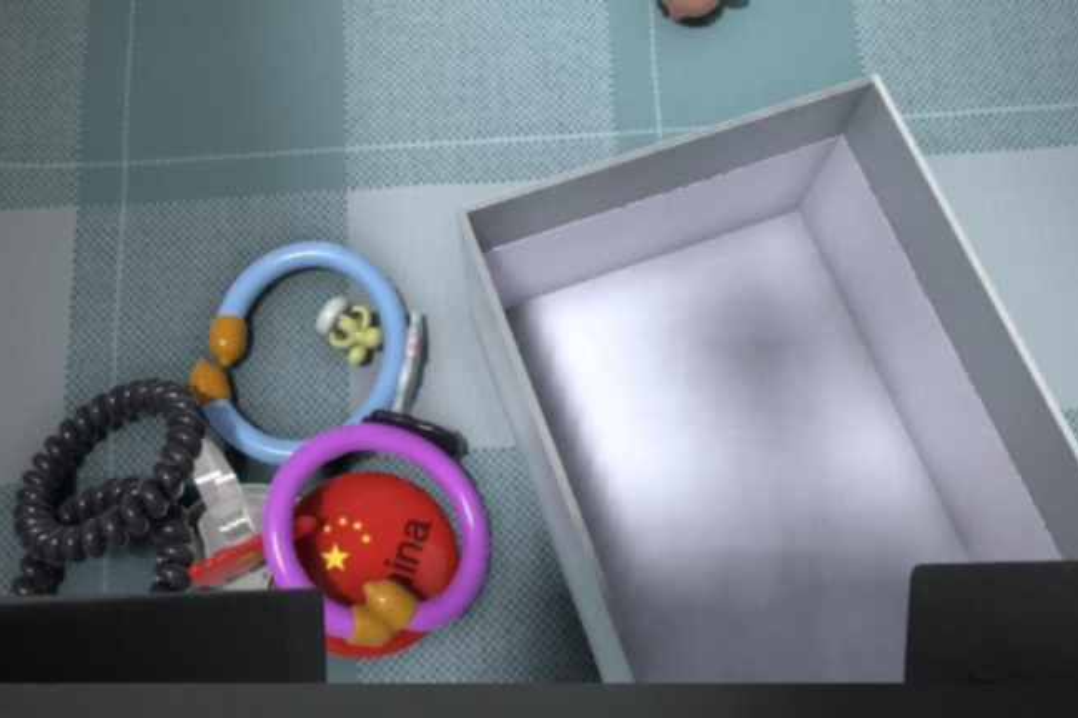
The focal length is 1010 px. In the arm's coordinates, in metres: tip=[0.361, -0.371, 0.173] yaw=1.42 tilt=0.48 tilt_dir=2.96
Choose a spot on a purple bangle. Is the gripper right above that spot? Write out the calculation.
Purple bangle: at (393, 434)
Where the gripper would land: (558, 667)
Gap right in the image ≈ -0.040 m
Gap up in the image ≈ 0.054 m
Image right, in the arm's axes = (cos(yaw), sin(yaw)) = (cos(1.42), sin(1.42)) = (0.150, 0.989)
Image up, in the arm's axes = (-sin(yaw), cos(yaw)) = (-0.989, 0.150)
Move = gap right × image right + gap up × image up = -0.040 × (0.150, 0.989) + 0.054 × (-0.989, 0.150) = (-0.059, -0.031) m
New position = tip + move = (0.361, -0.371) + (-0.059, -0.031) = (0.302, -0.402) m
Distance to move = √((-0.059)² + (-0.031)²) = 0.067 m
Lined up (within 0.02 m)? 0.067 ≥ 0.02, so no
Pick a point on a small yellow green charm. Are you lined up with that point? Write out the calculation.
Small yellow green charm: at (336, 311)
Where the gripper would land: (558, 667)
Gap right in the image ≈ -0.056 m
Gap up in the image ≈ 0.088 m
Image right, in the arm's axes = (cos(yaw), sin(yaw)) = (cos(1.42), sin(1.42)) = (0.150, 0.989)
Image up, in the arm's axes = (-sin(yaw), cos(yaw)) = (-0.989, 0.150)
Move = gap right × image right + gap up × image up = -0.056 × (0.150, 0.989) + 0.088 × (-0.989, 0.150) = (-0.095, -0.042) m
New position = tip + move = (0.361, -0.371) + (-0.095, -0.042) = (0.266, -0.413) m
Distance to move = √((-0.095)² + (-0.042)²) = 0.104 m
Lined up (within 0.02 m)? 0.104 ≥ 0.02, so no
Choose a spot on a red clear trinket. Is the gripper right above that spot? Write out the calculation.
Red clear trinket: at (235, 550)
Where the gripper would land: (558, 667)
Gap right in the image ≈ -0.074 m
Gap up in the image ≈ 0.025 m
Image right, in the arm's axes = (cos(yaw), sin(yaw)) = (cos(1.42), sin(1.42)) = (0.150, 0.989)
Image up, in the arm's axes = (-sin(yaw), cos(yaw)) = (-0.989, 0.150)
Move = gap right × image right + gap up × image up = -0.074 × (0.150, 0.989) + 0.025 × (-0.989, 0.150) = (-0.036, -0.069) m
New position = tip + move = (0.361, -0.371) + (-0.036, -0.069) = (0.325, -0.440) m
Distance to move = √((-0.036)² + (-0.069)²) = 0.078 m
Lined up (within 0.02 m)? 0.078 ≥ 0.02, so no
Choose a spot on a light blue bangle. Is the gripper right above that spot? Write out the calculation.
Light blue bangle: at (225, 339)
Where the gripper would land: (558, 667)
Gap right in the image ≈ -0.085 m
Gap up in the image ≈ 0.081 m
Image right, in the arm's axes = (cos(yaw), sin(yaw)) = (cos(1.42), sin(1.42)) = (0.150, 0.989)
Image up, in the arm's axes = (-sin(yaw), cos(yaw)) = (-0.989, 0.150)
Move = gap right × image right + gap up × image up = -0.085 × (0.150, 0.989) + 0.081 × (-0.989, 0.150) = (-0.093, -0.072) m
New position = tip + move = (0.361, -0.371) + (-0.093, -0.072) = (0.268, -0.443) m
Distance to move = √((-0.093)² + (-0.072)²) = 0.118 m
Lined up (within 0.02 m)? 0.118 ≥ 0.02, so no
